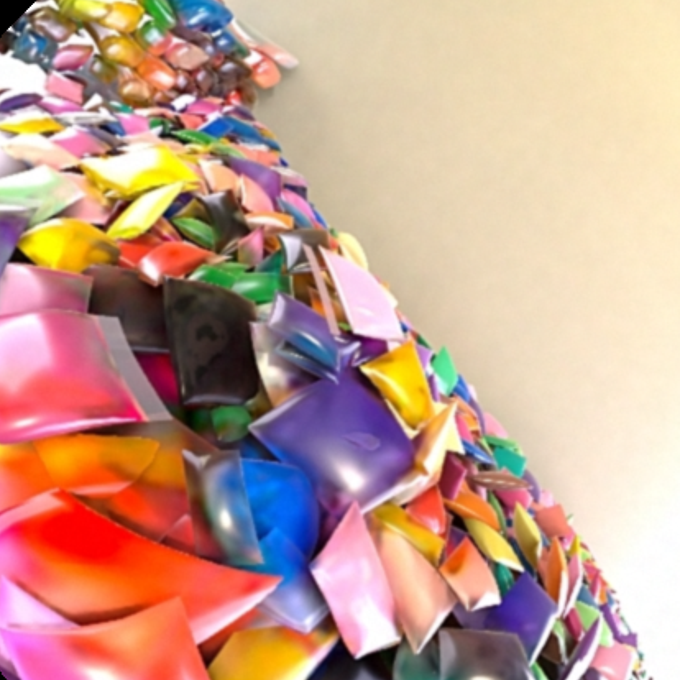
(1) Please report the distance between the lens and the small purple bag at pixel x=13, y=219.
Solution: The small purple bag at pixel x=13, y=219 sits about 3.9 inches away.
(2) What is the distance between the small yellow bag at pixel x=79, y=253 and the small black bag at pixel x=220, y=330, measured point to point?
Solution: It's about 3.6 inches.
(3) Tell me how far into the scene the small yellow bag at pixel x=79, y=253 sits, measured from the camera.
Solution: Its depth is about 5.2 inches.
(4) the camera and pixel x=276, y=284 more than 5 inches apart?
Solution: yep
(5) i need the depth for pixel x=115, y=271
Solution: Roughly 5.8 inches from the viewpoint.
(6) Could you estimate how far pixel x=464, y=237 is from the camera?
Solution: It's 23.0 inches away.
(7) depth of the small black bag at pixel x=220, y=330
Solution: Somewhere near 6.2 inches.
